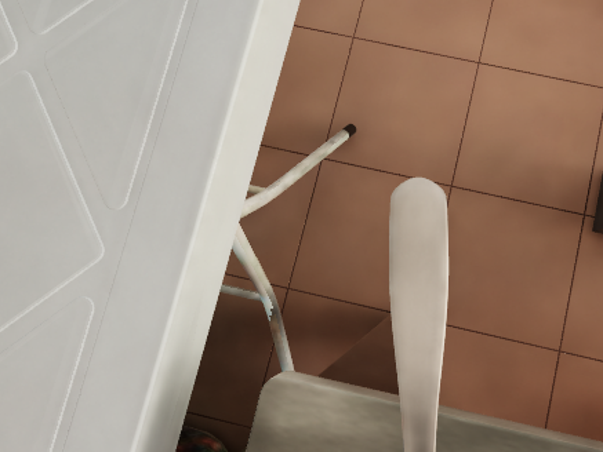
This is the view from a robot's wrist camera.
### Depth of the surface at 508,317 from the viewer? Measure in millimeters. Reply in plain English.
Close to 845mm.

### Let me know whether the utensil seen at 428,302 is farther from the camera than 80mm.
Yes

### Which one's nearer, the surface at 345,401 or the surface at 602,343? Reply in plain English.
Looks like the surface at 345,401.

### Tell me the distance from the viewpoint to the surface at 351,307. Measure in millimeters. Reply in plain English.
It's roughly 952mm from the lens.

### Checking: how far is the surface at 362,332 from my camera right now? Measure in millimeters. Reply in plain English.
938mm or so.

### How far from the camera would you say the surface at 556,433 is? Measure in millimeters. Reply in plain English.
That's 177mm.

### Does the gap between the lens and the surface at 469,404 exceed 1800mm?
No

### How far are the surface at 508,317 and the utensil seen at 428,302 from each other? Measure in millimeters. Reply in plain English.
Straight line: 855mm.

